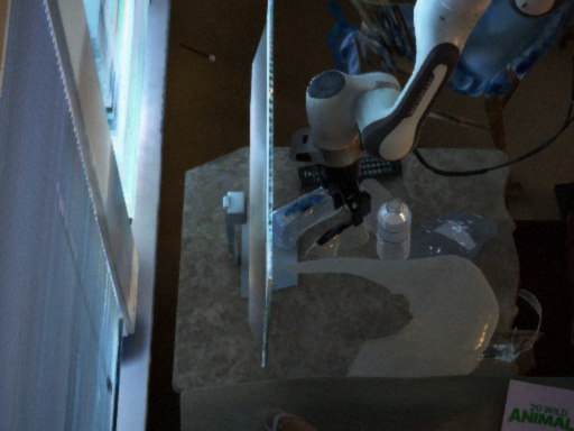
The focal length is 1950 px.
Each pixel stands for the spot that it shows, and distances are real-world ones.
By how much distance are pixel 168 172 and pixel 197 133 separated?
0.412 feet

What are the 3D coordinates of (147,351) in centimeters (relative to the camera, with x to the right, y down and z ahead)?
(-27.1, 26.5, 378.7)

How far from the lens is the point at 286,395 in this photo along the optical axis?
352.1cm

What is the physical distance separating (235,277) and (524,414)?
65.9 cm

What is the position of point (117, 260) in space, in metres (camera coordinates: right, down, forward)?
(-0.309, 0.083, 3.550)

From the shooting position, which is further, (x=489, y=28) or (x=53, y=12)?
(x=489, y=28)

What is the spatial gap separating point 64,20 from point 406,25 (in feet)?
4.34

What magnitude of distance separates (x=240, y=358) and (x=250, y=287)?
27.9cm

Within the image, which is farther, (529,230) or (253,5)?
(253,5)

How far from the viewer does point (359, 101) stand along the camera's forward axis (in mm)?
3515

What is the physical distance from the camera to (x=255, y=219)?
137.99 inches

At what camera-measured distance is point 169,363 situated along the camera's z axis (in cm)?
432.2

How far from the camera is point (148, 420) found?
425.6 centimetres

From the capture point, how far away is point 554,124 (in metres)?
4.60

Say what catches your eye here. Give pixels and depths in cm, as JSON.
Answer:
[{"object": "monitor", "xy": [269, 258], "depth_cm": 330.4}, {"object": "eyewear", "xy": [524, 294], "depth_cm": 399.2}, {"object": "curved translucent plastic sheet", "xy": [454, 289], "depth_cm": 367.9}, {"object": "rocking chair", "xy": [389, 64], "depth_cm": 425.2}, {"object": "clear plastic water bottle", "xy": [394, 248], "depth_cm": 373.3}]

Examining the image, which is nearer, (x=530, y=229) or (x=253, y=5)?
(x=530, y=229)

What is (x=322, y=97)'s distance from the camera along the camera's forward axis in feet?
11.41

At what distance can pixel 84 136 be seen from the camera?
10.407 ft
